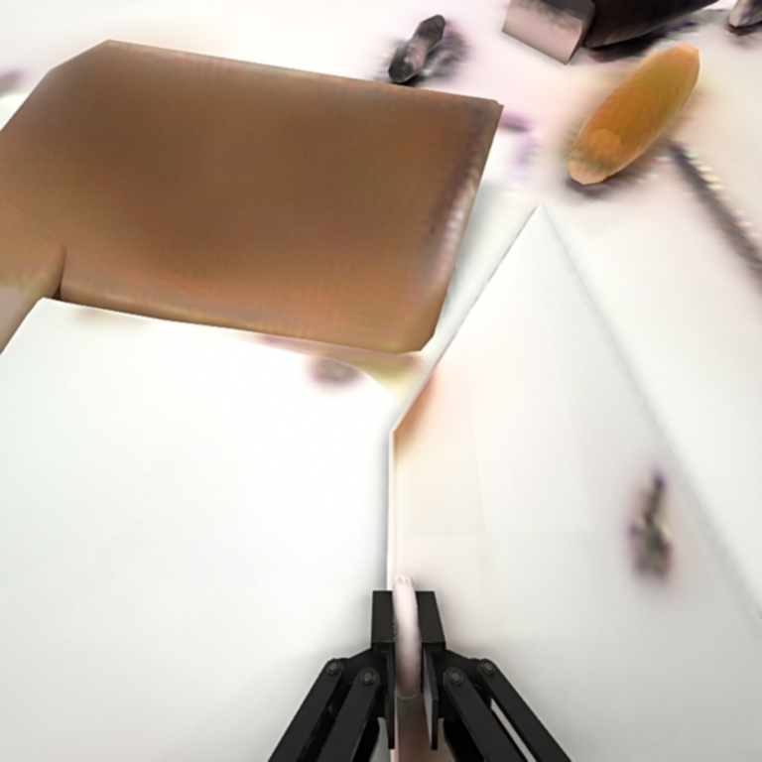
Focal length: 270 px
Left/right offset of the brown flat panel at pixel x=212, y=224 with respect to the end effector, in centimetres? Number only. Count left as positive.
+10.9
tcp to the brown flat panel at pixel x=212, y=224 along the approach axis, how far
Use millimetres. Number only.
65
